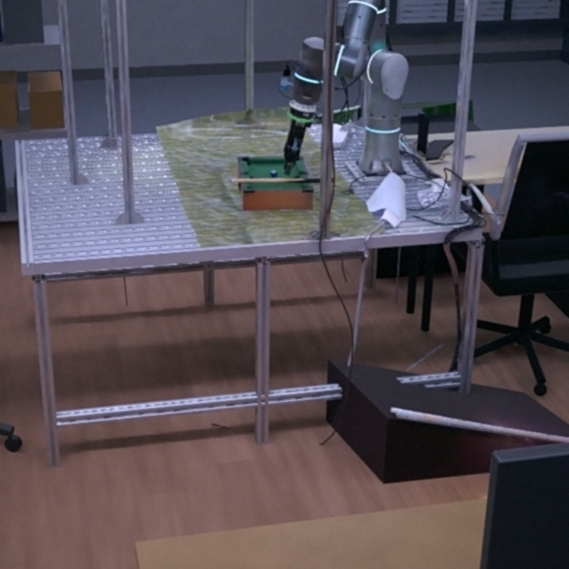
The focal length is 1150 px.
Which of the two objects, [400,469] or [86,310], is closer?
[400,469]

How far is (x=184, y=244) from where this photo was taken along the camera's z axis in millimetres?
3580

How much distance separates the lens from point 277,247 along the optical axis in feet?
11.82

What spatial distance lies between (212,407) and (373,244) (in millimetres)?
768

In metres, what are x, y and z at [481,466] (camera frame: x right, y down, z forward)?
(0.647, 0.597, 3.771)

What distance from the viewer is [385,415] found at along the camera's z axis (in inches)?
142.93

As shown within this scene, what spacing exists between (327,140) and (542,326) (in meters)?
1.55

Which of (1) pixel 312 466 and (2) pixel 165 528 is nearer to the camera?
(2) pixel 165 528

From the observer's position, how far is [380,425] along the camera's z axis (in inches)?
144.68

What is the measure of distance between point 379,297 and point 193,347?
0.91m

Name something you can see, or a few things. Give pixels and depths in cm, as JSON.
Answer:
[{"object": "office chair", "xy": [543, 203], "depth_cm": 392.2}, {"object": "wooden cue stick", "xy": [267, 180], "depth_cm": 388.7}, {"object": "white sheet", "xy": [385, 194], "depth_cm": 387.1}]

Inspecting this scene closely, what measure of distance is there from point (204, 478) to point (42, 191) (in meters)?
1.15

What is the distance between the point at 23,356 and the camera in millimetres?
4459

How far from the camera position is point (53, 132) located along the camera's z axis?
5.37 meters

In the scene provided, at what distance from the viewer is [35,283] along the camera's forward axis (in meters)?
3.49

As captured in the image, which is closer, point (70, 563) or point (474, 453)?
point (70, 563)

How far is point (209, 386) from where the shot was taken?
4275mm

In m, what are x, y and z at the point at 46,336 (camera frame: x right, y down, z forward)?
(-0.741, 0.162, 3.575)
